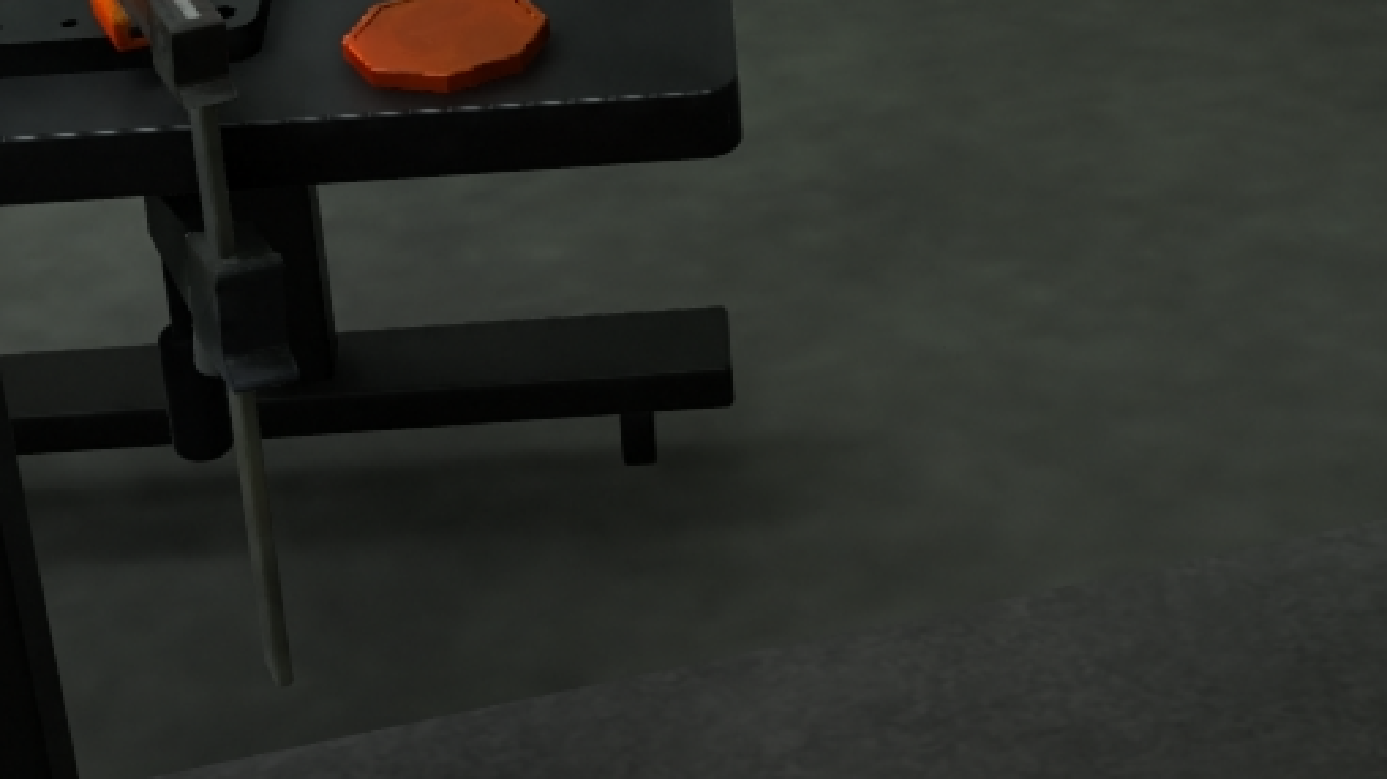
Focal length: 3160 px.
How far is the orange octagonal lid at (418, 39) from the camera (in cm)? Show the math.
Real span ≈ 6.7 cm
Endpoints: (344, 39), (547, 39)
Span in the image = 547 − 344 = 203 px
Depth = focal length × real span ÷ span in the image = 3160 × 6.7 ÷ 203 = 104.3 cm
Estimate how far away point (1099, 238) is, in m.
2.53
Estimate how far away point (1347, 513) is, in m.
2.18
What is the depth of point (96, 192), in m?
1.02
